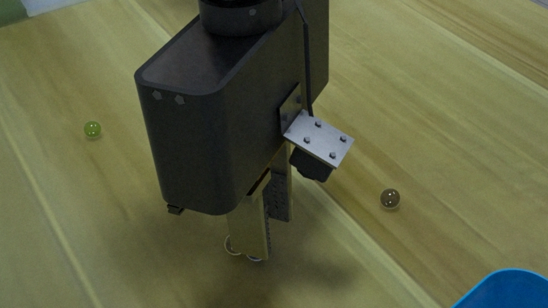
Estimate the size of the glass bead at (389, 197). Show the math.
Real span ≈ 1.4 cm
Opposite edges: (382, 205), (397, 190)
Apparent span = √((397 - 382)² + (205 - 190)²) = 21 px
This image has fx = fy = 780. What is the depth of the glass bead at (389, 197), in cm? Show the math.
Distance = focal length · real span / apparent span = 780 · 1.4 / 21 = 52.0 cm
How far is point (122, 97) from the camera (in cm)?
67.6
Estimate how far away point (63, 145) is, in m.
0.62
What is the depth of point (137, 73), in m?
0.36
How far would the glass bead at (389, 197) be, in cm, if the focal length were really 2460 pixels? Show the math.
Distance = focal length · real span / apparent span = 2460 · 1.4 / 21 = 164.0 cm
